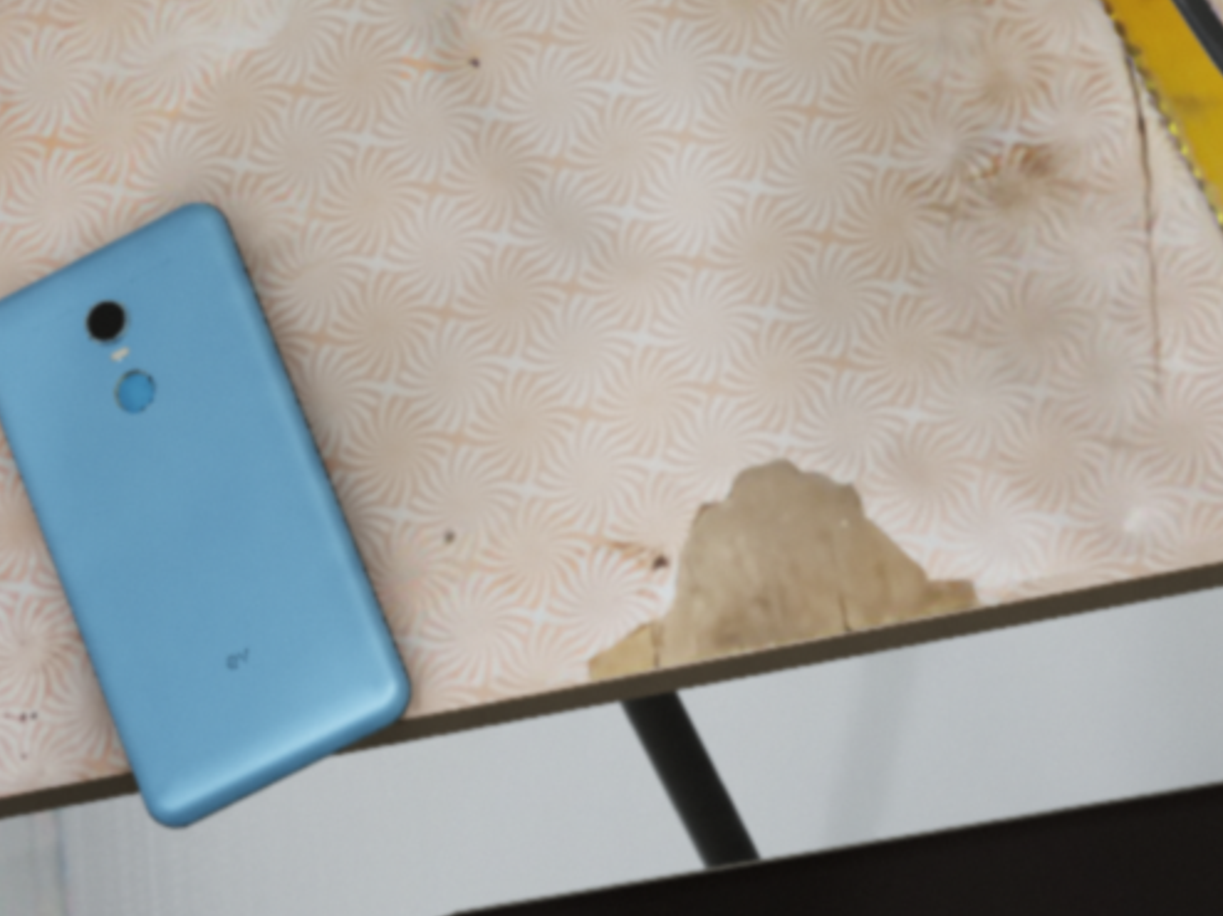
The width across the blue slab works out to 0.08 metres.
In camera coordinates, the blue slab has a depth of 1.86 metres.
